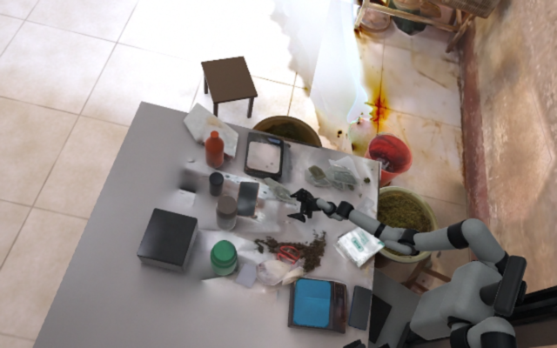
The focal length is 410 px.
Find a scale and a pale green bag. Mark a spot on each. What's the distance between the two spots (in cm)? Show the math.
Scale: at (265, 140), depth ≈ 195.5 cm
Pale green bag: at (278, 190), depth ≈ 184.2 cm
Difference across the image ≈ 24.1 cm
Depth difference = 195.5 − 184.2 = 11.3 cm
Straight-line distance = √(difference across the image² + depth difference²) = √(24.1² + 11.3²) = 26.6 cm
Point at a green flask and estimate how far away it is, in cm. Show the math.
Position in the image: (218, 263)
Edges: (210, 257), (236, 257)
Size in pixels = 236 − 210 = 26 px
True size ≈ 9.9 cm
Depth = focal length × true size / size in pixels = 410 × 9.9 / 26 = 156.1 cm
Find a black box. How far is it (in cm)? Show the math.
Position in the image: (174, 242)
Edges: (159, 266), (176, 213)
Size in pixels = √((176 − 159)² + (266 − 213)²) = 56 px
True size ≈ 21.4 cm
Depth = focal length × true size / size in pixels = 410 × 21.4 / 56 = 156.7 cm
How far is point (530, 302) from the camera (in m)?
1.16
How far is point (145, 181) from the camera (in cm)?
179.7
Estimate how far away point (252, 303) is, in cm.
163.1
